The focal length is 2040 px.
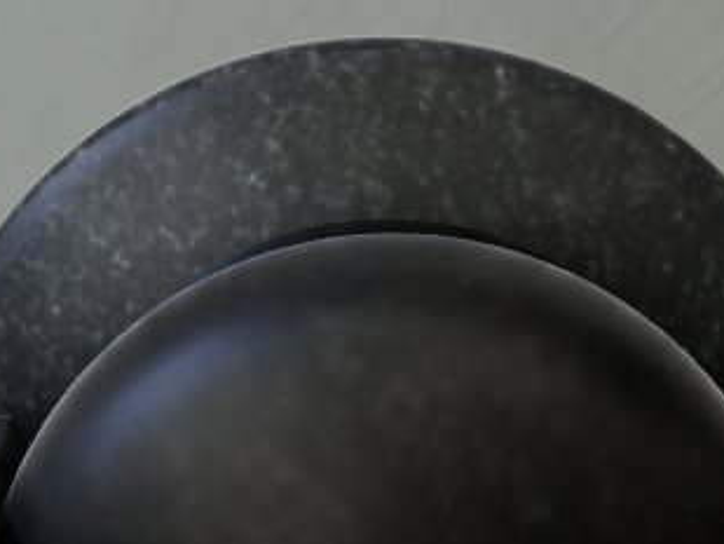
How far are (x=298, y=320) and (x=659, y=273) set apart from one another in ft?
0.097

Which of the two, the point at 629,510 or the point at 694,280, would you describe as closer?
the point at 629,510

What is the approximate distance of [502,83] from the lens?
123 mm

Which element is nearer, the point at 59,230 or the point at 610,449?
the point at 610,449

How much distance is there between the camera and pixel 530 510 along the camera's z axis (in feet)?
0.339

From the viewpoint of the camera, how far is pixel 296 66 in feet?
0.402

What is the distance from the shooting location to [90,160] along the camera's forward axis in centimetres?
12.4

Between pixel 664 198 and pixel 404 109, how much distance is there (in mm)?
17

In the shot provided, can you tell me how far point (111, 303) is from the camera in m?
0.123

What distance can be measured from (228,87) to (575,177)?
0.022 meters

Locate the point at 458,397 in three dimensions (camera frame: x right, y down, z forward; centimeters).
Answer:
(0.5, 0.6, 10.3)

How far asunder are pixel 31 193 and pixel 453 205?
1.03 inches

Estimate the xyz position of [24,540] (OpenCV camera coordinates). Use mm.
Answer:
(-18, 14, 107)

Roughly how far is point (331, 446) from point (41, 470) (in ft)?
0.053

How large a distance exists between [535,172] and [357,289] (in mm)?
22

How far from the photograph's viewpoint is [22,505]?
108 mm

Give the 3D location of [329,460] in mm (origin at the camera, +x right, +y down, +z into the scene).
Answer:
(-2, 9, 103)

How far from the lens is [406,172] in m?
0.122

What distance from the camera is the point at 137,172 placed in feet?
0.404

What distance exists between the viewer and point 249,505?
0.103 m
